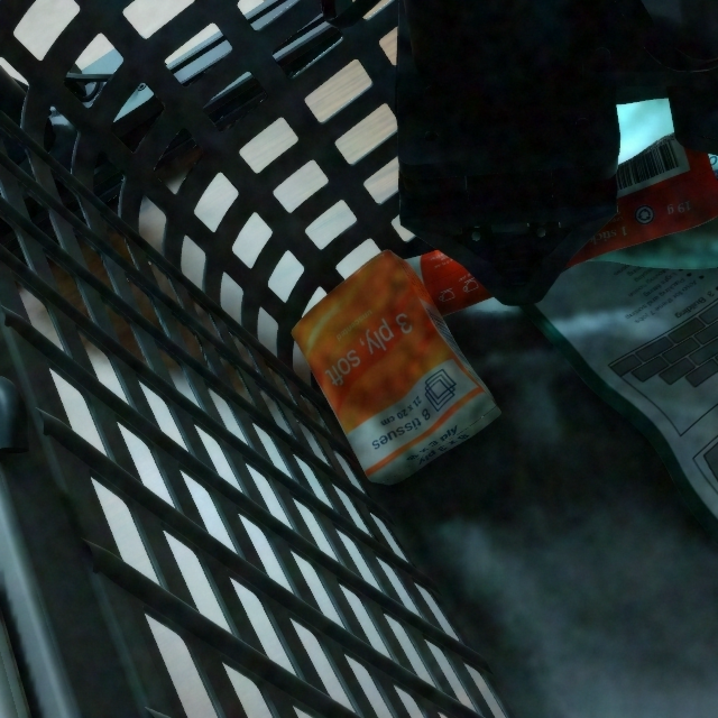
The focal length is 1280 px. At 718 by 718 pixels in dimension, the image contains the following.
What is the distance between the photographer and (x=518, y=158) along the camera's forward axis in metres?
0.372

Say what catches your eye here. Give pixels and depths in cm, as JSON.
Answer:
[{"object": "orange tissue pack", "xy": [376, 334], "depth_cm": 47.5}, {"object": "grey plastic basket", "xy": [571, 622], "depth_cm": 41.8}]

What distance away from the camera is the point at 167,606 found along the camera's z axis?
219 mm

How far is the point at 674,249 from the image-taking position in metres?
0.455

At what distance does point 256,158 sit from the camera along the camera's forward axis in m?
0.695

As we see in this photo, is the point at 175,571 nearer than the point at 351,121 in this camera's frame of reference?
Yes

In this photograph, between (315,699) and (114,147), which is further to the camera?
(114,147)

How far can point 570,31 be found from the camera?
1.224 feet

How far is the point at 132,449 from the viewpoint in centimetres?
60.7

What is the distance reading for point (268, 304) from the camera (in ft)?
1.628

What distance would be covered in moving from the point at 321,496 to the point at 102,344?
236 mm

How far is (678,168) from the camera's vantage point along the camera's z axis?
443 mm

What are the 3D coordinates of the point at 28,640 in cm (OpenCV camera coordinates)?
(-4.6, 3.9, 17.7)

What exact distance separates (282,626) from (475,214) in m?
0.169

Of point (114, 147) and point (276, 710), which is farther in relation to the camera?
point (114, 147)

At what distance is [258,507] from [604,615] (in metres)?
0.147

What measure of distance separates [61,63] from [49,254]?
4.62 inches

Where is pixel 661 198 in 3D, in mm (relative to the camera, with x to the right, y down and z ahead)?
(105, -56, 445)
